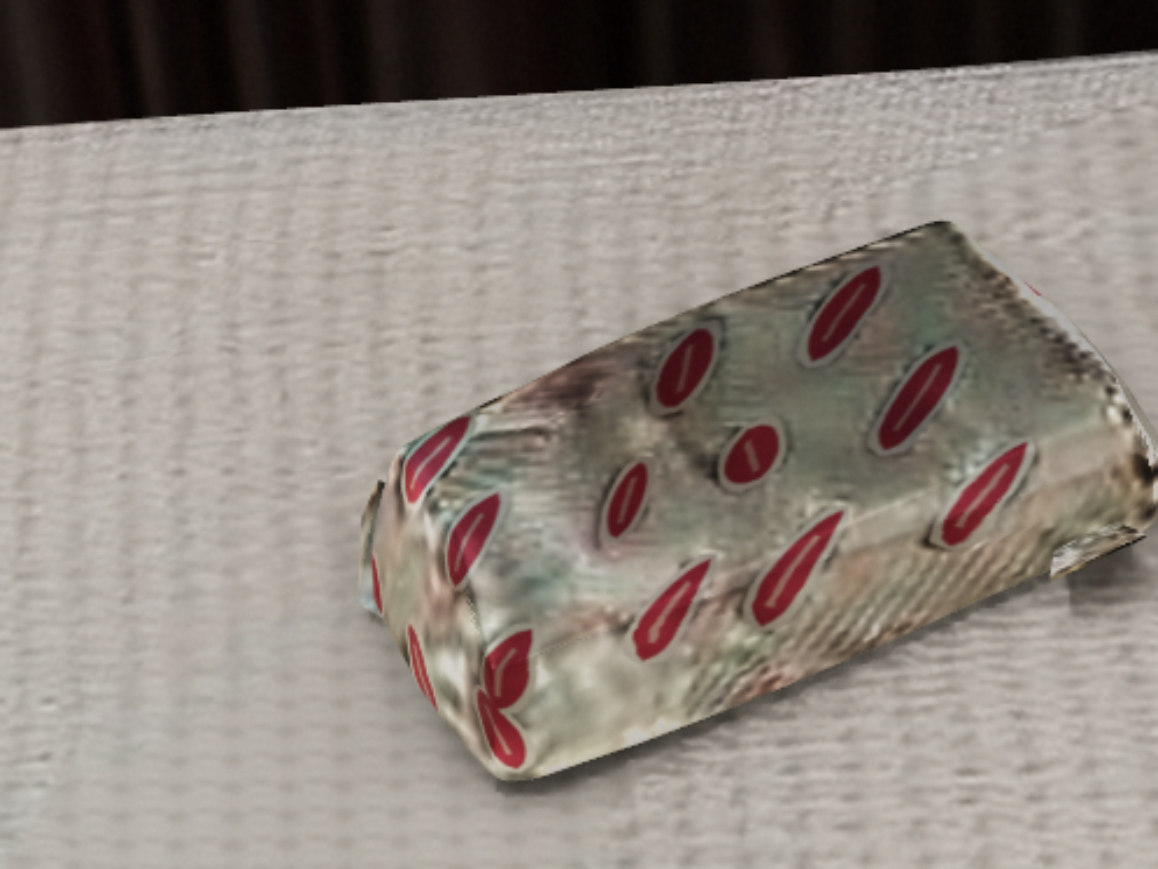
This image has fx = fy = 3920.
longest dimension the silver foil snack bag
Report lengths in cm.
Answer:
15.8 cm.
what is distance of the silver foil snack bag to the camera
Report lengths in cm.
Answer:
80.0 cm.
